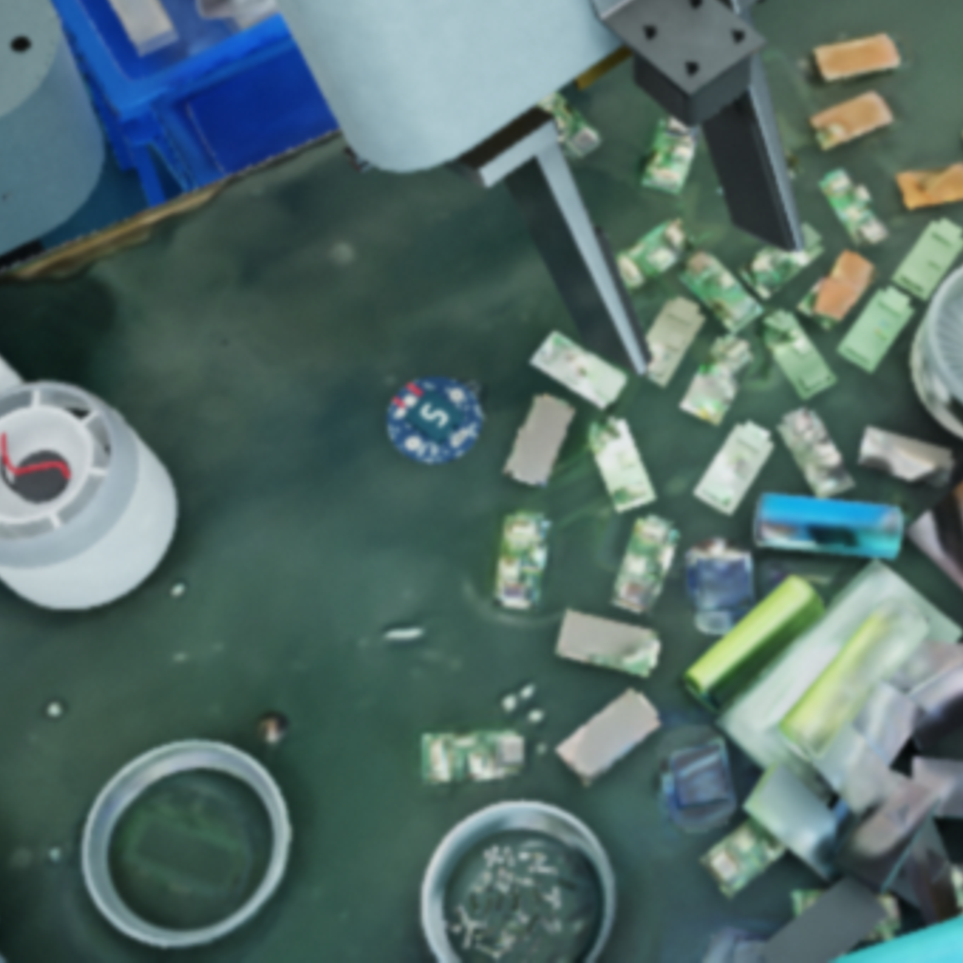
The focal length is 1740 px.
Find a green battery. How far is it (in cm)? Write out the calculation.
Pixel: (749, 658)
Edge pixels: (696, 698), (812, 588)
Size in pixels = √((812 − 696)² + (698 − 588)²) = 160 px
Physical size ≈ 5.2 cm
Depth = focal length × physical size ÷ size in pixels = 1740 × 5.2 ÷ 160 = 56.5 cm
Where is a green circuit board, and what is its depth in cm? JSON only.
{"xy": [927, 264], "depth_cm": 64.1}
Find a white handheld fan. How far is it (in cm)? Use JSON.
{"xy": [9, 499], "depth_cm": 52.2}
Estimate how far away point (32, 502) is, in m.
0.521
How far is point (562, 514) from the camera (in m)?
0.585
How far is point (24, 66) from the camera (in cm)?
109.5
